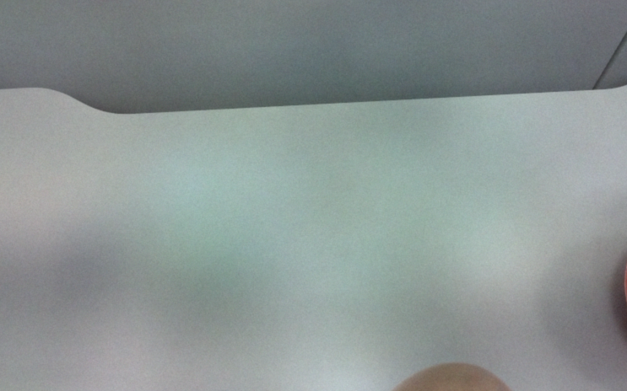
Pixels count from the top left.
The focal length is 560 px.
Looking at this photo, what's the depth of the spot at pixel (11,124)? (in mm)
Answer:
~341 millimeters.
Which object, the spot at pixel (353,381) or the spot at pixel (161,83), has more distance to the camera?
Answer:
The spot at pixel (161,83).
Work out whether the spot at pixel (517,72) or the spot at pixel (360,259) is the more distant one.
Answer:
The spot at pixel (517,72).
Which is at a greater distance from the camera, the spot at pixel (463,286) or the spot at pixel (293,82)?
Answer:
The spot at pixel (293,82).
